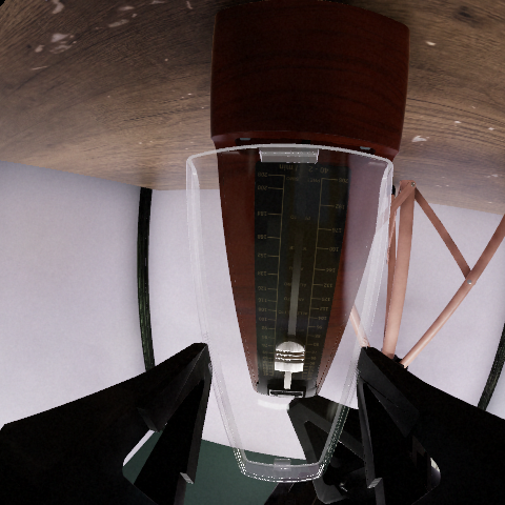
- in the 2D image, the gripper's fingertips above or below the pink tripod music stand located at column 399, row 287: below
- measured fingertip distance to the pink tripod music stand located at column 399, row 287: 264 mm
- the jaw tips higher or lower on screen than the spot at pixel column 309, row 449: higher
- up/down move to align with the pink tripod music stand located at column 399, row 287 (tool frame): down 85 mm
